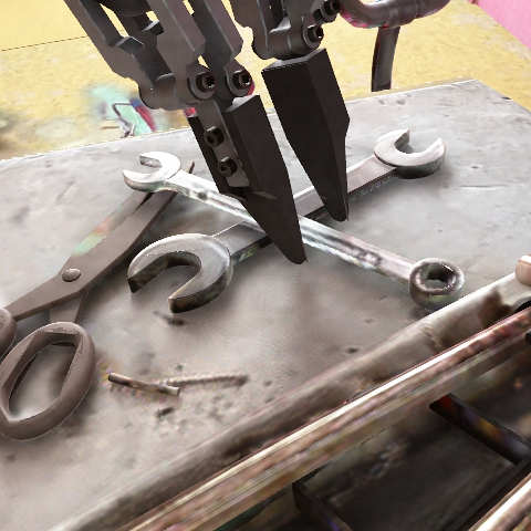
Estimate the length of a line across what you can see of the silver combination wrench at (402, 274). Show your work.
Physical size ~ 5.3 cm
Endpoints: (317, 248), (462, 292)
Size in the image = sqrt((462 - 317)**2 + (292 - 248)**2) = 152 px
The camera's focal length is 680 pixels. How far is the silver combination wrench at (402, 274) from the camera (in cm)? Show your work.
Distance from the camera = focal length * physical size / size in the image = 680 * 5.3 / 152 = 23.7 cm
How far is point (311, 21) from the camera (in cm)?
21.5
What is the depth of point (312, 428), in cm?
12.0
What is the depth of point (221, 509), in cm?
10.9
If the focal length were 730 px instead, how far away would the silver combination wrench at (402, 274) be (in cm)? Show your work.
Distance from the camera = focal length * physical size / size in the image = 730 * 5.3 / 152 = 25.5 cm
